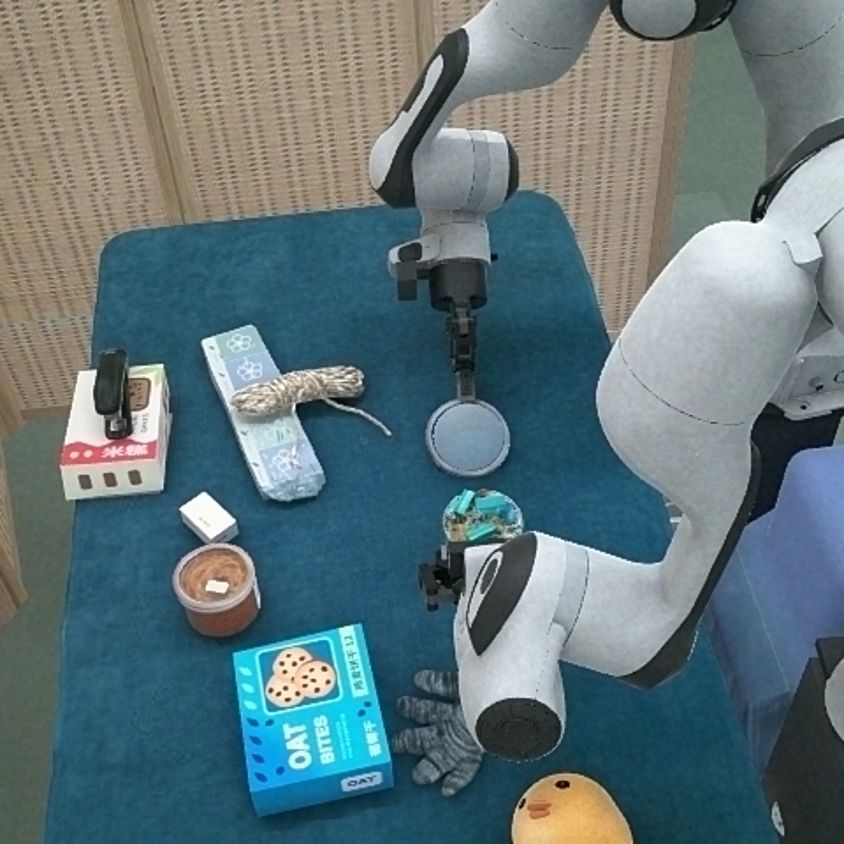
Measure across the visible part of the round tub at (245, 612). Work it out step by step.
Real span: about 7.8 cm
Endpoints: (193, 627), (259, 600)
Apparent span = sqrt((259 - 193)^2 + (627 - 600)^2) = 71 px
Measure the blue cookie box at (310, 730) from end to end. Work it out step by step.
Real span: about 16.8 cm
Endpoints: (290, 640), (326, 801)
Apparent span = sqrt((326 - 290)^2 + (801 - 640)^2) = 165 px
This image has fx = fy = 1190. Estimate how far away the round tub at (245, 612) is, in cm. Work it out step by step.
Distance = focal length * real span / apparent span = 1190 * 7.8 / 71 = 130.7 cm
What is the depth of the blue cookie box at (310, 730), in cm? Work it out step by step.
Distance = focal length * real span / apparent span = 1190 * 16.8 / 165 = 121.2 cm
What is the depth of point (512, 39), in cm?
122.7
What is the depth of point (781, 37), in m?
1.150
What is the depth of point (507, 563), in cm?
96.6
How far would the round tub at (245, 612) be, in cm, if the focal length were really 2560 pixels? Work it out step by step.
Distance = focal length * real span / apparent span = 2560 * 7.8 / 71 = 281.2 cm
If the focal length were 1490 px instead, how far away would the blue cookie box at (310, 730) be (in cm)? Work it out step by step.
Distance = focal length * real span / apparent span = 1490 * 16.8 / 165 = 151.7 cm
